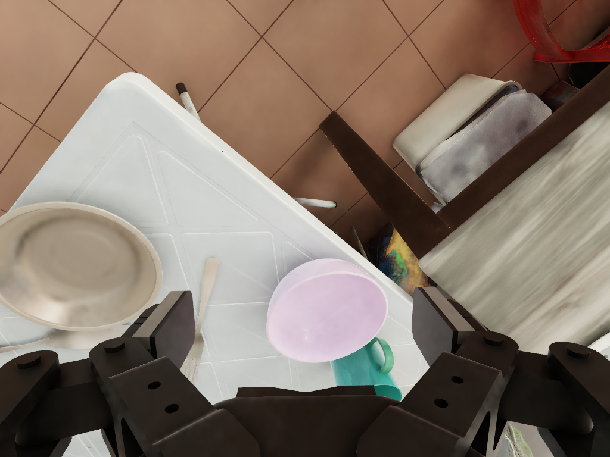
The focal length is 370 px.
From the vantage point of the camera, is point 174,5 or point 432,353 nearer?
point 432,353

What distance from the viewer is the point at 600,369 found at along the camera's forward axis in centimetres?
8.8

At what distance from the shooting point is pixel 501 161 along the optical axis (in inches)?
22.61

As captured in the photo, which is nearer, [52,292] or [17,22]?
[52,292]

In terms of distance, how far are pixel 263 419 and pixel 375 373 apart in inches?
18.29

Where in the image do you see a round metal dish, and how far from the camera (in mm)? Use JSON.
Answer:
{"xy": [92, 282], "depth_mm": 435}

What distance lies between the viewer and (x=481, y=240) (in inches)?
20.64

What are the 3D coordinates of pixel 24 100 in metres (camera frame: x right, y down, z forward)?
(-0.745, -0.339, 0.994)

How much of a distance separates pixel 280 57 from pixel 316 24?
0.426 ft

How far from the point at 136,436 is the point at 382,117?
1.23m

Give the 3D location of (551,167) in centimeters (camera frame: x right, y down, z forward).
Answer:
(31.7, -7.8, 48.1)

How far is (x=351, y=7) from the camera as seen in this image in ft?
3.35

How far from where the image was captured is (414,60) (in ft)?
3.69

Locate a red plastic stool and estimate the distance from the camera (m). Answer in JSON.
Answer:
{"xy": [534, 28], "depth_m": 1.018}

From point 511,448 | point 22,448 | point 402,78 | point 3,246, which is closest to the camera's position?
point 22,448

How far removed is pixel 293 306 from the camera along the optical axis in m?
0.51

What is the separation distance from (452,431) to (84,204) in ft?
1.23

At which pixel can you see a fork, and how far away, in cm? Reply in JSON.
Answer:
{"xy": [208, 280], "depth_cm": 46.3}

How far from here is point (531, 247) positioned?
55.0cm

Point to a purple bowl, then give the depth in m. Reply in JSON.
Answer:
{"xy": [305, 326], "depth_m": 0.513}

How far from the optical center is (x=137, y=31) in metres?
0.96
